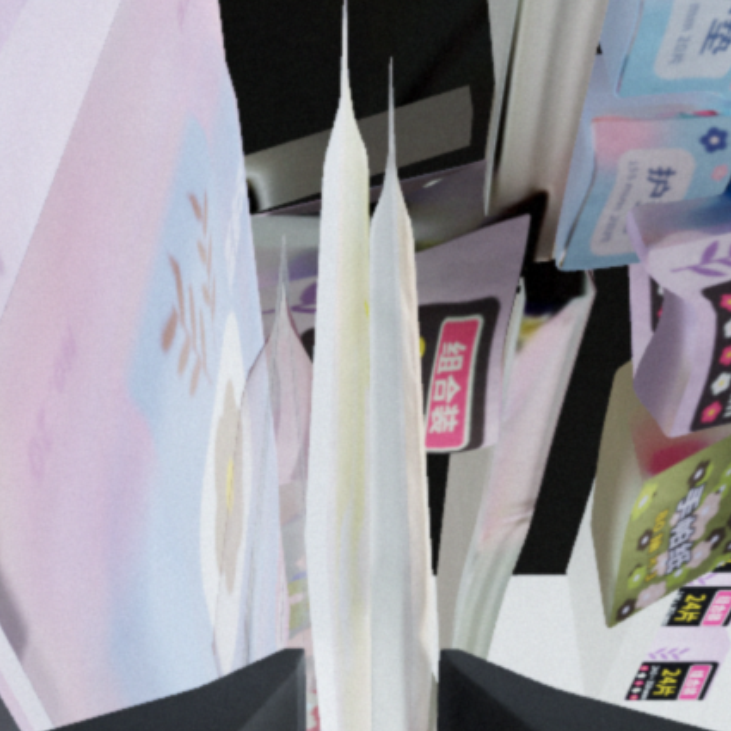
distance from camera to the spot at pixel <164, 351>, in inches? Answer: Roughly 7.6 inches
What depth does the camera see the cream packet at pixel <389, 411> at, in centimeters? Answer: Roughly 21.7 centimeters
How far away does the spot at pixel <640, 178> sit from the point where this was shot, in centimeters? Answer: Roughly 60.3 centimeters
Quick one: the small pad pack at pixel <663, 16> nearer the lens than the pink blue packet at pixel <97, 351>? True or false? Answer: False
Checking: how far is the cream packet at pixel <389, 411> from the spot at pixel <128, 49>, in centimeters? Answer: Roughly 9.1 centimeters
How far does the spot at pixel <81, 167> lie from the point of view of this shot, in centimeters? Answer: Roughly 15.8 centimeters
